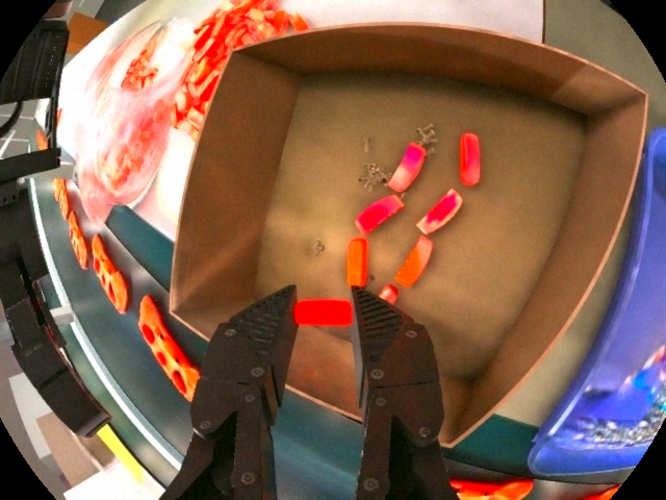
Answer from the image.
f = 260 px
**what's the real distance the small oblong block seen at [427, 226] to the surface at [276, 441]
Measure in mm. Digits only.**
274

**From the camera, how far is the orange controller shell seen at [150, 306]? Measure in mm. Digits only.**
248

**Range to the small oblong block seen at [427, 226]? Measure in mm. Digits only.**
149

**Which is nearest the camera out of the surface at [498, 418] and the surface at [276, 441]?**
surface at [498, 418]

**Between the surface at [455, 88] and the surface at [152, 416], which is nearer the lens?**
surface at [455, 88]

